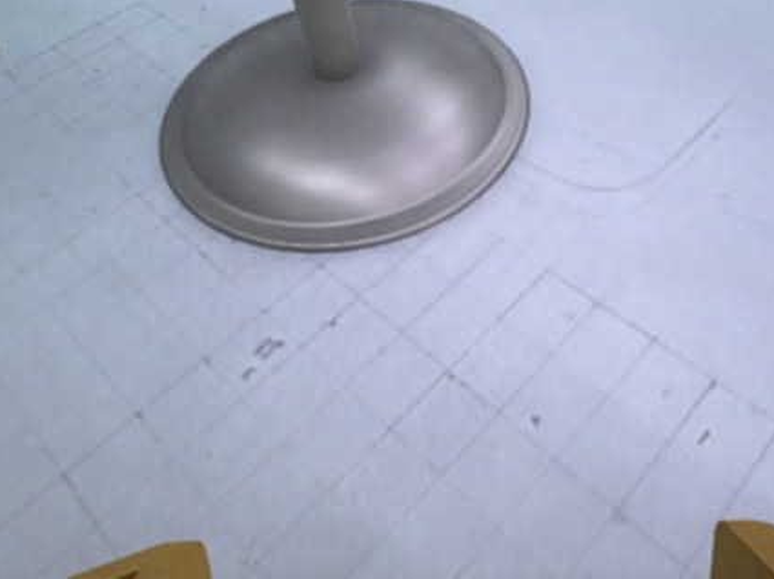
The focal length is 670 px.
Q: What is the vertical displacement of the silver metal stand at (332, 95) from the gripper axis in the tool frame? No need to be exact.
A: Moving 3 cm up aligns it.
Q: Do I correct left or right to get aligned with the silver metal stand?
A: left
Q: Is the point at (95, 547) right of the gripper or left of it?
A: Left, judging by the image.
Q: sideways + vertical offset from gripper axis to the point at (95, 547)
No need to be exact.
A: It's 9 cm left and 7 cm down in the gripper's frame.
